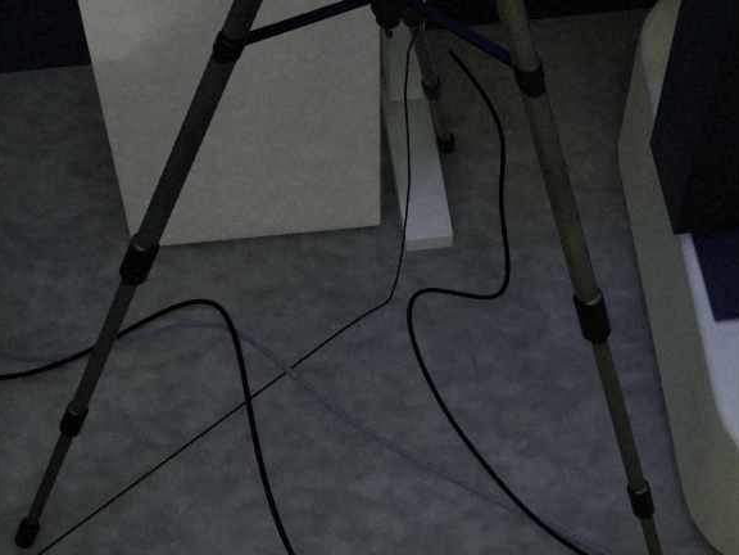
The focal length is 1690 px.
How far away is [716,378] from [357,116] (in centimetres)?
59.2

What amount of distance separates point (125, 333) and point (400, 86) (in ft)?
1.824

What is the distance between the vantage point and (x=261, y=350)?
2.335m

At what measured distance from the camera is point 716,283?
6.704 feet

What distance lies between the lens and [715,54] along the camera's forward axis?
181.3 cm

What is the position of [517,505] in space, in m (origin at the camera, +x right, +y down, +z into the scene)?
(0.192, 0.296, 2.200)

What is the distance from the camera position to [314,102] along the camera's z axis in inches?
86.43

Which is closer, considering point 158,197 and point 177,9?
point 158,197

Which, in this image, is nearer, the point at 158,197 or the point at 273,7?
the point at 158,197

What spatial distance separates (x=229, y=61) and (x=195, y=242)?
2.758ft

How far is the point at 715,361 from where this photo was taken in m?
1.986

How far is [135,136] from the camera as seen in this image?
7.266ft

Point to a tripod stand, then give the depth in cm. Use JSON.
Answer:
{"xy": [581, 271], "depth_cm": 174.0}

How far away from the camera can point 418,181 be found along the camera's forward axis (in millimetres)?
2461

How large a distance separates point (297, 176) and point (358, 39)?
291 millimetres

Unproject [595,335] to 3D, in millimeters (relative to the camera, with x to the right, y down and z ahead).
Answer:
(239, 62, 1790)

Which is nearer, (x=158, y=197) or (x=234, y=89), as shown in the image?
(x=158, y=197)

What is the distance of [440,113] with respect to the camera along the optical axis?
93.26 inches
